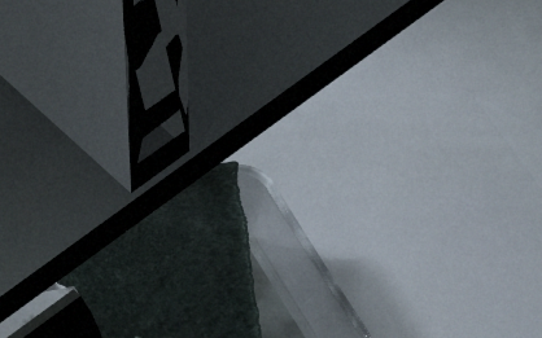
Query: How far is point 57,227 to point 331,236? Use m. No need to be exact.
Result: 0.8
Query: Verify: point 171,88 has smaller depth from the camera than point 384,75. Answer yes or no.
Result: Yes
Query: Is point 57,227 more in the foreground than point 381,298? Answer yes or no.
Result: Yes
Query: Could you check which is nearer to the camera, point 331,236 or point 192,84?
Result: point 192,84
Query: How far is point 457,174 from me, looking through this camera? Use m. No need to be exact.
Result: 2.4
Query: Kindly provide the distance between point 384,75 and point 381,298. Use m. No need to be exact.
Result: 0.2
